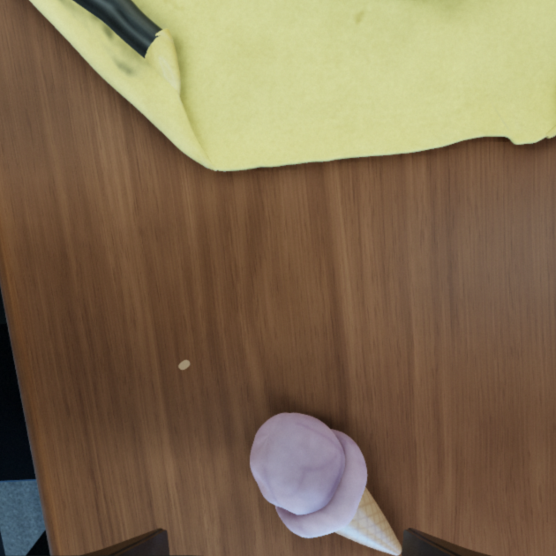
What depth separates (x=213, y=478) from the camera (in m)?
0.212

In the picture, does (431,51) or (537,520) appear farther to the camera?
(537,520)

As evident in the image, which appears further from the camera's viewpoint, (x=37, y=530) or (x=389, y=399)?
(x=37, y=530)

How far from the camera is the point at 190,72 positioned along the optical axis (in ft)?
0.571

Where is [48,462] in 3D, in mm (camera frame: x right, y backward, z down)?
(-107, -215, 86)

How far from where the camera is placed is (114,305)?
0.198 meters

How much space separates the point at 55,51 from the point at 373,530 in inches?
9.21

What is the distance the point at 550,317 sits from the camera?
187 millimetres

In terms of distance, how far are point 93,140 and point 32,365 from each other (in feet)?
0.342

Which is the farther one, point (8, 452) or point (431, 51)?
point (8, 452)

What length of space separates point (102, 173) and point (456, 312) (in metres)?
0.159

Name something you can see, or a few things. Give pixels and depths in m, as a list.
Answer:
- ice cream cone [318, 461]: 0.166 m

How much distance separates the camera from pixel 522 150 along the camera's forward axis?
175 millimetres

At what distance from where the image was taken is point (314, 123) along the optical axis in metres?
0.175

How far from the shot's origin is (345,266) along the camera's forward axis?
18.8 centimetres

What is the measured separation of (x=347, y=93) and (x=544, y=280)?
0.362 ft

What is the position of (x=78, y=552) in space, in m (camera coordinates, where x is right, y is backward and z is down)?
(-0.097, -0.224, 0.132)

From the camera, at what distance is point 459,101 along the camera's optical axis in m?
0.169
